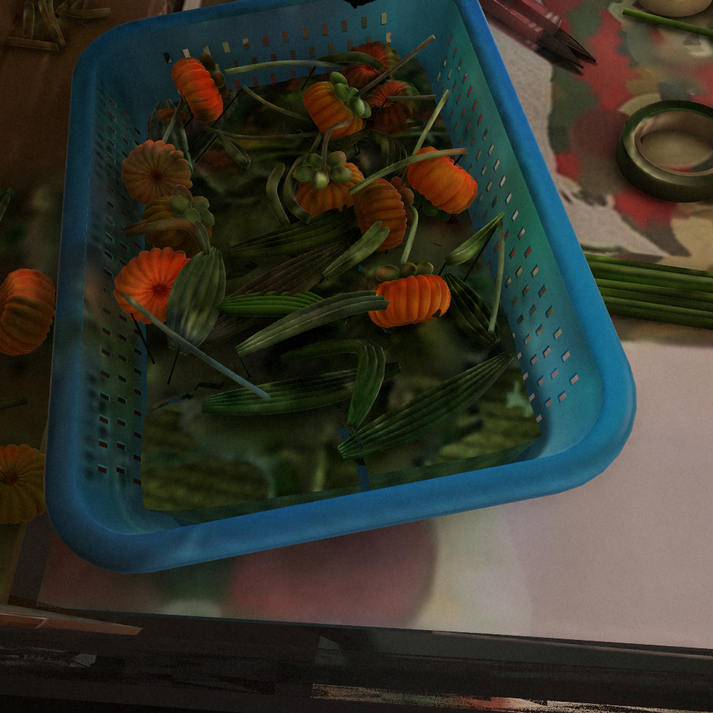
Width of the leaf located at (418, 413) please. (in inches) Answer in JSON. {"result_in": 0.6}
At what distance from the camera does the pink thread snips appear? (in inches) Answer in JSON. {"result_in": 15.8}
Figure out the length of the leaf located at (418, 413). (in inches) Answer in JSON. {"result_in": 2.9}
